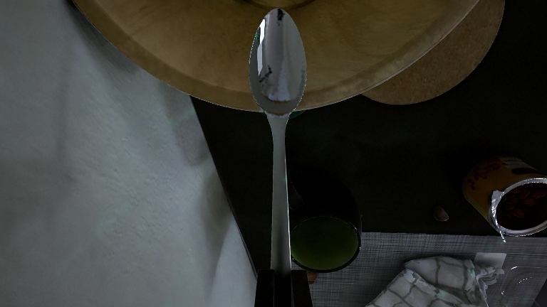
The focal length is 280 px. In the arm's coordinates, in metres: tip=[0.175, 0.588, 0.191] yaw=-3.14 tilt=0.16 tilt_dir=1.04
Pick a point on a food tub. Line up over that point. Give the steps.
Food tub: pixel (492, 179)
Where the gripper would land: (292, 115)
Gap right in the image ≈ 0.252 m
Gap up in the image ≈ -0.066 m
Image right, in the arm's axes = (cos(yaw), sin(yaw)) = (cos(-3.14), sin(-3.14)) = (-1.000, -0.002)
Image up, in the arm's axes = (-sin(yaw), cos(yaw)) = (0.002, -1.000)
Move = gap right · image right + gap up · image up = 0.252 · (-1.000, -0.002) + (-0.066) · (0.002, -1.000) = (-0.252, 0.065) m
Target = tip + move = (0.175, 0.588) + (-0.252, 0.065) = (-0.077, 0.653) m
Distance to move = √((-0.252)² + 0.065²) = 0.260 m
Lined up before moving (within 0.02 m)? 0.260 ≥ 0.02, so no
